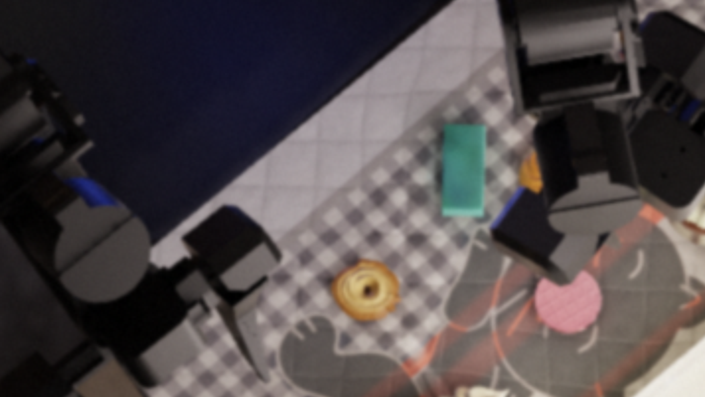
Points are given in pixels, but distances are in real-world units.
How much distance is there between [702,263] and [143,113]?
2.344ft

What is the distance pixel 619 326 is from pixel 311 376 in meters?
0.21

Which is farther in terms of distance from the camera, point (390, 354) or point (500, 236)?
point (390, 354)

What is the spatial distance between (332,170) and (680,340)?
26.1cm

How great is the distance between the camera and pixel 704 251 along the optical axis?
287.0 centimetres

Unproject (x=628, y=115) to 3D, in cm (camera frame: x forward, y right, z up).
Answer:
(264.6, 17.1, 5.1)

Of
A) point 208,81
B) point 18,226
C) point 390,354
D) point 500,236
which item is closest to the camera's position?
point 18,226

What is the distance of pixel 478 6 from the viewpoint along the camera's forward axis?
9.570 ft

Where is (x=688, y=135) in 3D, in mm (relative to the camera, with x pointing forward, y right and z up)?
(2648, 208, 39)

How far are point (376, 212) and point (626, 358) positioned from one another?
196 mm

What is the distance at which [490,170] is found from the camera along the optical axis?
2889 mm

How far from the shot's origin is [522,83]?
101.36 inches

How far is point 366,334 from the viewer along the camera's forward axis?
9.398 ft

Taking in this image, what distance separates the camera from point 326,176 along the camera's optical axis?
289.2cm

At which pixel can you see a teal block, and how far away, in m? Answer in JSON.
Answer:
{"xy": [459, 155], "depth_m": 2.873}

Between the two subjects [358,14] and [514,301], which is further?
[358,14]

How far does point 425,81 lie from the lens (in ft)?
9.53

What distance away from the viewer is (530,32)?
253.6 cm

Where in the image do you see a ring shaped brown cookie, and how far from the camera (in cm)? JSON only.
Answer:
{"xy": [350, 285], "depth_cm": 286.4}
